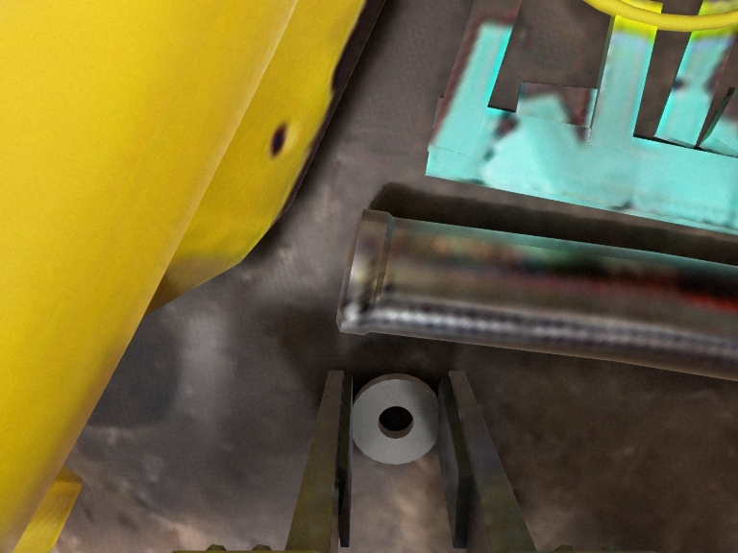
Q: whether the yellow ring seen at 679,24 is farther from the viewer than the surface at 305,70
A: Yes
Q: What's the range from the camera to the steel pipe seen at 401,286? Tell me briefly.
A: About 136 millimeters from the camera.
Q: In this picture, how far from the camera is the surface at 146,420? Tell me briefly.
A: 181 millimeters, roughly.
